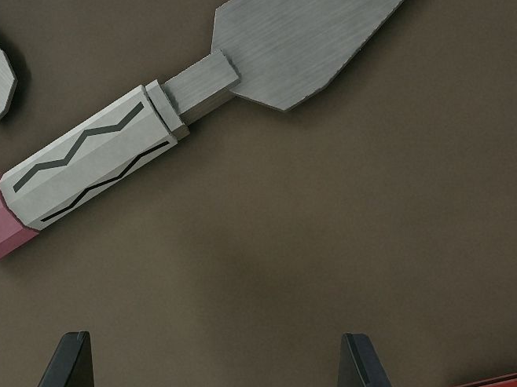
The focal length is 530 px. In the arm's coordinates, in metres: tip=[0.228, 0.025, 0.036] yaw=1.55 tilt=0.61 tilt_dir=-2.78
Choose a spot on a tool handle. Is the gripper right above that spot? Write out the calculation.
Tool handle: pixel (107, 134)
Spot straight below the gripper: (254, 345)
Offset right in the picture: about -0.052 m
Offset up in the picture: about 0.079 m
Picture right, in the arm's axes = (cos(yaw), sin(yaw)) = (cos(1.55), sin(1.55)) = (0.021, 1.000)
Picture up, in the arm's axes = (-sin(yaw), cos(yaw)) = (-1.000, 0.021)
Move = offset right * picture right + offset up * picture up = -0.052 * (0.021, 1.000) + 0.079 * (-1.000, 0.021) = (-0.080, -0.050) m
New position = tip + move = (0.228, 0.025) + (-0.080, -0.050) = (0.148, -0.025) m
Length of the move = sqrt((-0.080)^2 + (-0.050)^2) = 0.094 m
Lined up (within 0.02 m)? 0.094 >= 0.02, so no
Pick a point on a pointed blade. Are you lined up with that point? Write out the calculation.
Pointed blade: pixel (280, 62)
Spot straight below the gripper: (254, 345)
Offset right in the picture: about 0.014 m
Offset up in the picture: about 0.108 m
Picture right, in the arm's axes = (cos(yaw), sin(yaw)) = (cos(1.55), sin(1.55)) = (0.021, 1.000)
Picture up, in the arm's axes = (-sin(yaw), cos(yaw)) = (-1.000, 0.021)
Move = offset right * picture right + offset up * picture up = 0.014 * (0.021, 1.000) + 0.108 * (-1.000, 0.021) = (-0.108, 0.016) m
New position = tip + move = (0.228, 0.025) + (-0.108, 0.016) = (0.120, 0.041) m
Length of the move = sqrt((-0.108)^2 + 0.016^2) = 0.109 m
Lined up (within 0.02 m)? 0.109 >= 0.02, so no
